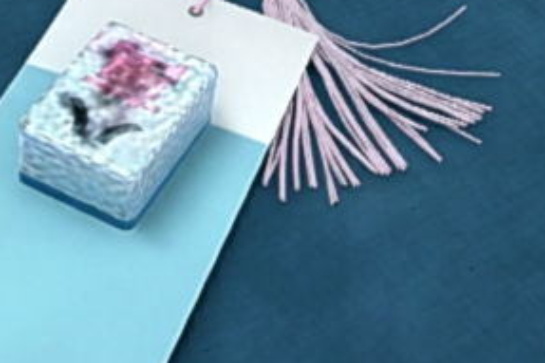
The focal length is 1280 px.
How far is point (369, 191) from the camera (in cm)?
32.8
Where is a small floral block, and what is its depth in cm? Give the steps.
Pixel: (145, 114)
Edges: (58, 199), (171, 45)
Size in pixels = √((171 - 58)² + (199 - 45)²) = 191 px
Real size ≈ 4.7 cm
Distance from the camera = focal length · real size / size in pixels = 1280 · 4.7 / 191 = 31.5 cm
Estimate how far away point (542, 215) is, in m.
0.330
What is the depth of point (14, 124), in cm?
32.4
